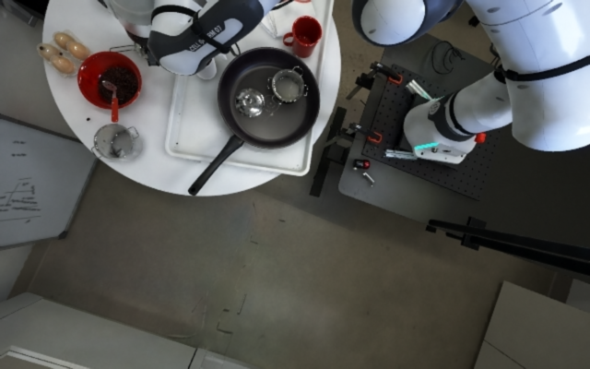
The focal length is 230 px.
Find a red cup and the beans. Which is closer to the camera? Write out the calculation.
Red cup: pixel (300, 35), depth ≈ 75.1 cm
Beans: pixel (132, 89), depth ≈ 67.4 cm
Depths: 67.4 < 75.1
Closer: beans
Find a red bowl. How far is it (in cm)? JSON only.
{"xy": [97, 67], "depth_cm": 65.4}
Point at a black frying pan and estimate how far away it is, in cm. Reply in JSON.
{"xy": [276, 124], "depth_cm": 74.2}
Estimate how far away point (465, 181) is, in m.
0.731
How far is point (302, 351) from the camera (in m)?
1.486
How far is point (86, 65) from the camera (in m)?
0.632
